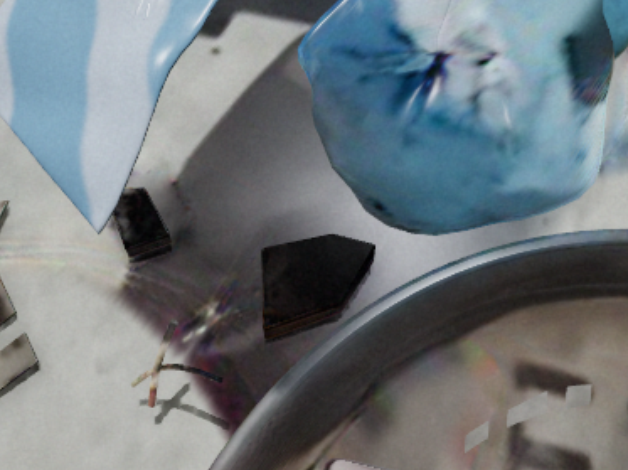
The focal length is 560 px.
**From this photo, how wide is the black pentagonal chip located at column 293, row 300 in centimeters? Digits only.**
3.1

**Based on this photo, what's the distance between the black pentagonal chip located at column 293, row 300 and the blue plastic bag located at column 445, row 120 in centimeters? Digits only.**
6.6

